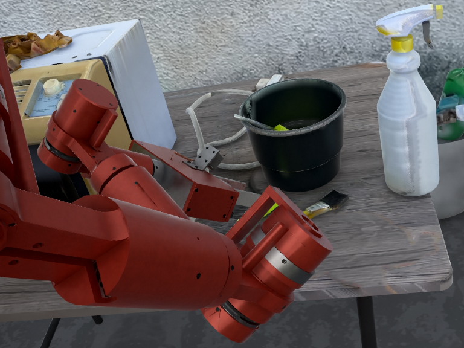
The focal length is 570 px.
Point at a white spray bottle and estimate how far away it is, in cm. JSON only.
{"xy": [403, 100], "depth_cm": 77.1}
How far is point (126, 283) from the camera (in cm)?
33.0
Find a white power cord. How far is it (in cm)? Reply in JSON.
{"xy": [194, 122], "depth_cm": 96.1}
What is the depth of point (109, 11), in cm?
176.2
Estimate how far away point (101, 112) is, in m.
0.601
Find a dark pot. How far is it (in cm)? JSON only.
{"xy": [312, 142], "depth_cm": 84.6}
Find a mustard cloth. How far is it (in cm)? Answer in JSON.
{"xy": [23, 46], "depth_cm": 91.0}
